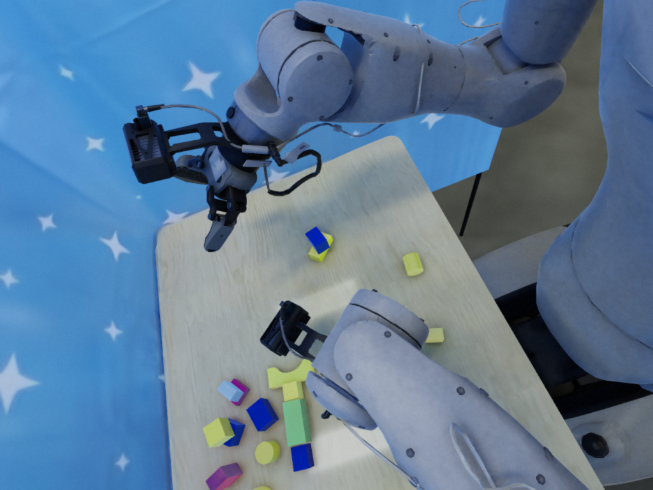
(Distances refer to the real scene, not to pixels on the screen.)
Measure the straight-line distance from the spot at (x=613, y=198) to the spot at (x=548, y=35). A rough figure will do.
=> Measured in 3D, the distance from the spot at (x=613, y=198) to the spot at (x=548, y=35) is 20 cm.
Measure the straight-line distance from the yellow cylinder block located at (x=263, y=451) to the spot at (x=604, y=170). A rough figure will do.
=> Measured in 3D, the distance from the yellow cylinder block located at (x=263, y=451) to the spot at (x=604, y=170) is 167 cm.
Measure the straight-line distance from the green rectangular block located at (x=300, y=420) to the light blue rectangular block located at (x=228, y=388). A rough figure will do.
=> Measured in 3D, the distance from the green rectangular block located at (x=300, y=420) to the light blue rectangular block located at (x=228, y=388) is 12 cm.
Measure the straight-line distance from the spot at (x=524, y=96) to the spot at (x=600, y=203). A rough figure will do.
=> Measured in 3D, the distance from the spot at (x=524, y=96) to the spot at (x=600, y=203) is 19 cm.
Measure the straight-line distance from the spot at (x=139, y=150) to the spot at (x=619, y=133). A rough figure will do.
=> Measured in 3D, the distance from the spot at (x=139, y=150) to the spot at (x=619, y=133) is 39 cm.
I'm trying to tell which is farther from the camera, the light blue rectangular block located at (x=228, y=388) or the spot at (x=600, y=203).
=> When the light blue rectangular block located at (x=228, y=388) and the spot at (x=600, y=203) are compared by camera distance, the farther is the light blue rectangular block located at (x=228, y=388).
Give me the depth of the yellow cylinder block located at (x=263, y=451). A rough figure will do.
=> The camera sees the yellow cylinder block located at (x=263, y=451) at a depth of 50 cm.
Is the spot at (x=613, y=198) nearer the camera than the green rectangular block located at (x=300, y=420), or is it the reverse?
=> Between the spot at (x=613, y=198) and the green rectangular block located at (x=300, y=420), the lens is nearest to the spot at (x=613, y=198).
